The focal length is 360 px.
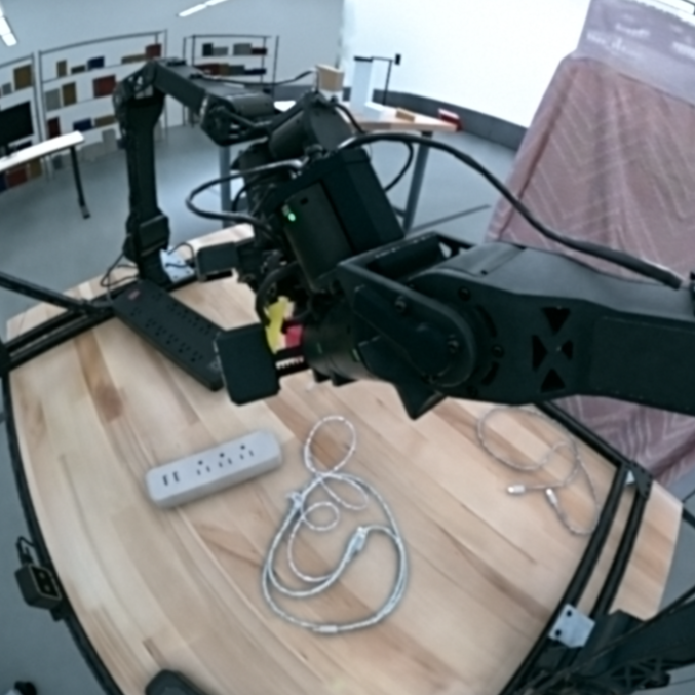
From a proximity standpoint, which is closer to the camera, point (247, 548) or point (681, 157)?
point (247, 548)

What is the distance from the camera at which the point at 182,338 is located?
21.24 inches

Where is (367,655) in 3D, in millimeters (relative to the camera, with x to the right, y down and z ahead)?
(17, 329, 284)

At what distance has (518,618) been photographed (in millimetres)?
312

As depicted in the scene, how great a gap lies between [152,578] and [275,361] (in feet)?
1.009

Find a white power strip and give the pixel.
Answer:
[207,476]

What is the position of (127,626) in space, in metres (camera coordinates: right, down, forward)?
(-0.247, 0.311, 0.261)

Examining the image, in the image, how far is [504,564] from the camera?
1.202 ft

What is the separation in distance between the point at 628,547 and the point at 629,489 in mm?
123

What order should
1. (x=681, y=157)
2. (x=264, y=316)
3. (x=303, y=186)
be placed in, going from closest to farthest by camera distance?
(x=303, y=186), (x=264, y=316), (x=681, y=157)

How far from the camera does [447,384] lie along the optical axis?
0.140 m

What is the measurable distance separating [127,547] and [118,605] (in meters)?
0.075

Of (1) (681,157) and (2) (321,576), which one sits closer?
(2) (321,576)

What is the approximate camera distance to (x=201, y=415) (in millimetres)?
485

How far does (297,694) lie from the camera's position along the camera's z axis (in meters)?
0.244

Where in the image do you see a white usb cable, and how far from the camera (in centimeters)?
(308, 454), 45.8 centimeters

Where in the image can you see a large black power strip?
[172, 338]

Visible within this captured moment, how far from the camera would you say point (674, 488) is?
93.8 cm

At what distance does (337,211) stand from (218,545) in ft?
1.253

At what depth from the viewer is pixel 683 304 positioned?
83 mm
